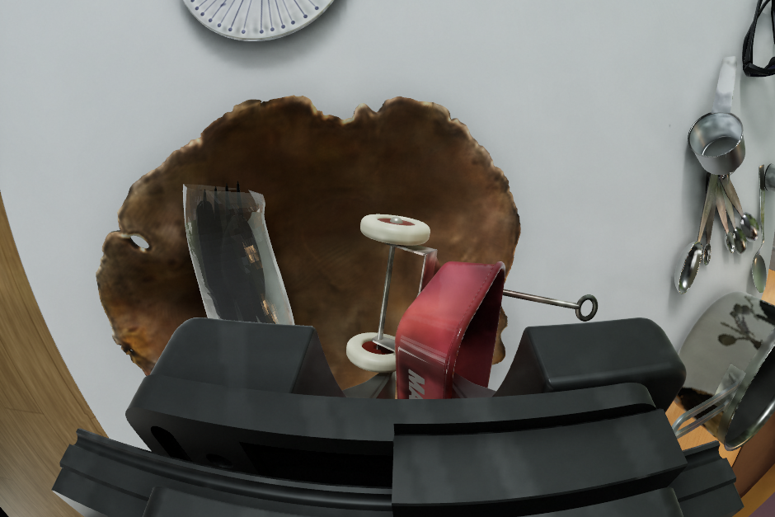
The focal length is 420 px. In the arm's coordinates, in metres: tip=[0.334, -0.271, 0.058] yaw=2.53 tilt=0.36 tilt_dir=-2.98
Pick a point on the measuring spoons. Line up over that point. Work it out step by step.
Measuring spoons: pixel (720, 193)
Spot straight below the gripper: (370, 276)
Error right in the picture ≈ 0.347 m
Error up in the picture ≈ 0.033 m
Picture right, in the arm's axes = (cos(yaw), sin(yaw)) = (cos(2.53), sin(2.53)) = (-0.819, 0.574)
Picture up, in the arm's axes = (-sin(yaw), cos(yaw)) = (-0.574, -0.819)
Move = error right · picture right + error up · picture up = 0.347 · (-0.819, 0.574) + 0.033 · (-0.574, -0.819) = (-0.303, 0.172) m
Target = tip + move = (0.334, -0.271) + (-0.303, 0.172) = (0.031, -0.099) m
Distance to move = √((-0.303)² + 0.172²) = 0.348 m
Lined up already (within 0.02 m)? 0.348 ≥ 0.02, so no
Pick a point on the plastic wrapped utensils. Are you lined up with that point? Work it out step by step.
Plastic wrapped utensils: pixel (217, 216)
Spot straight below the gripper: (370, 276)
Error right in the picture ≈ -0.075 m
Error up in the picture ≈ 0.056 m
Picture right, in the arm's axes = (cos(yaw), sin(yaw)) = (cos(2.53), sin(2.53)) = (-0.819, 0.574)
Picture up, in the arm's axes = (-sin(yaw), cos(yaw)) = (-0.574, -0.819)
Move = error right · picture right + error up · picture up = -0.075 · (-0.819, 0.574) + 0.056 · (-0.574, -0.819) = (0.029, -0.089) m
Target = tip + move = (0.334, -0.271) + (0.029, -0.089) = (0.363, -0.360) m
Distance to move = √(0.029² + (-0.089)²) = 0.094 m
Lined up (within 0.02 m)? 0.094 ≥ 0.02, so no
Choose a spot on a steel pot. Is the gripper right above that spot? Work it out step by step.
Steel pot: pixel (737, 355)
Spot straight below the gripper: (370, 276)
Error right in the picture ≈ 0.337 m
Error up in the picture ≈ -0.115 m
Picture right, in the arm's axes = (cos(yaw), sin(yaw)) = (cos(2.53), sin(2.53)) = (-0.819, 0.574)
Picture up, in the arm's axes = (-sin(yaw), cos(yaw)) = (-0.574, -0.819)
Move = error right · picture right + error up · picture up = 0.337 · (-0.819, 0.574) + (-0.115) · (-0.574, -0.819) = (-0.210, 0.288) m
Target = tip + move = (0.334, -0.271) + (-0.210, 0.288) = (0.124, 0.017) m
Distance to move = √((-0.210)² + 0.288²) = 0.356 m
Lined up (within 0.02 m)? 0.356 ≥ 0.02, so no
